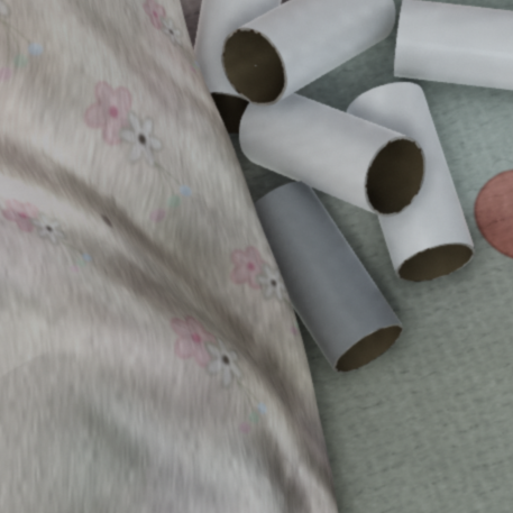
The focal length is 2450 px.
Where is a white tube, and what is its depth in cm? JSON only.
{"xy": [310, 136], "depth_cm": 126.4}
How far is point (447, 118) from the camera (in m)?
1.343
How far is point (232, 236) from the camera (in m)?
1.235
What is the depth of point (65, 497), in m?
1.109
